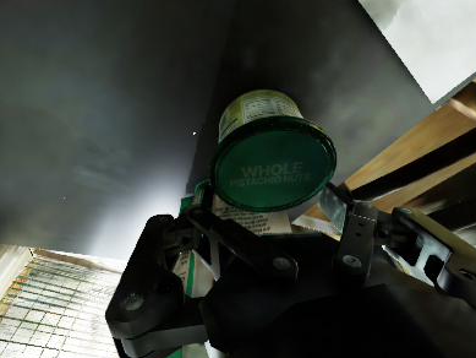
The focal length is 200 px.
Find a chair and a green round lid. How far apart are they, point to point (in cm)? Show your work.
Chair: at (474, 98), depth ~ 45.5 cm
Green round lid: at (247, 173), depth ~ 14.2 cm
Gap in the image plane ~ 56.1 cm
Depth gap = 45.5 - 14.2 = 31.3 cm
Distance = sqrt(gap in the image plane**2 + depth gap**2) = sqrt(56.1**2 + 31.3**2) = 64.2 cm
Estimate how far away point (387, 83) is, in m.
0.177
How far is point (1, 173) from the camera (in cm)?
24.0
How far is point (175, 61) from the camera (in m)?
0.160
